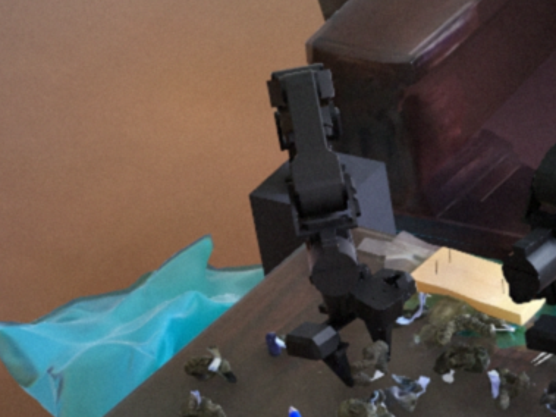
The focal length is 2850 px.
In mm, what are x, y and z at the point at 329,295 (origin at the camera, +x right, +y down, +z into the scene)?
(63, 107, 3489)

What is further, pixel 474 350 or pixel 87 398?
pixel 87 398

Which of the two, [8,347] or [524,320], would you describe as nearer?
[524,320]

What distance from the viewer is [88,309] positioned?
15.263ft

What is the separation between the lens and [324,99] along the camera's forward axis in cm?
365.3

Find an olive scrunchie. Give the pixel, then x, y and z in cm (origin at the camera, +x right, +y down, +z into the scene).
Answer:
(456,323), at (22.8, 14.6, 361.6)

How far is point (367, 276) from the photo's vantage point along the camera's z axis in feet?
11.457

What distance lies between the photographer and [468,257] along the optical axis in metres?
3.728

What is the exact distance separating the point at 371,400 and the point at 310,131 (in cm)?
33.9

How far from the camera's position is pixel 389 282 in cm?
348.0

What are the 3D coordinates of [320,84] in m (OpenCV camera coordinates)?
(0.054, -0.157, 3.609)

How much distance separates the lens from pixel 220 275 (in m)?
4.647

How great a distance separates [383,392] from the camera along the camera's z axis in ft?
11.482

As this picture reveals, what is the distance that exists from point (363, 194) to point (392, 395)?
1.844 feet

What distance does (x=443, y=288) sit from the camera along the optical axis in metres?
3.677

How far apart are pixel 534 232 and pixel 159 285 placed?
4.348 feet

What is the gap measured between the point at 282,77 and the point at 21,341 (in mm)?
1071

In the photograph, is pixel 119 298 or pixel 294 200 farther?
pixel 119 298
